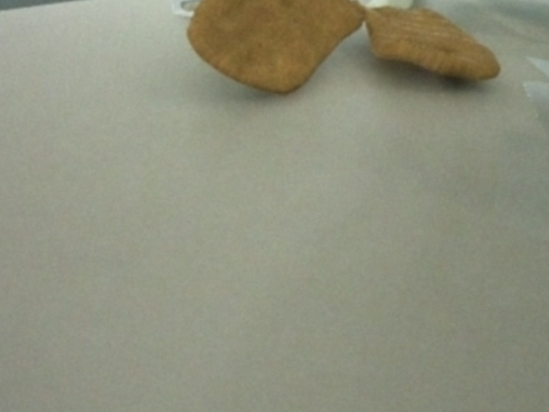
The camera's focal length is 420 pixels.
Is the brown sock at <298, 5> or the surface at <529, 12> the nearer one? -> The brown sock at <298, 5>
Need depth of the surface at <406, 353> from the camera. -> 92 mm
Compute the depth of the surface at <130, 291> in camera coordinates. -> 103 mm
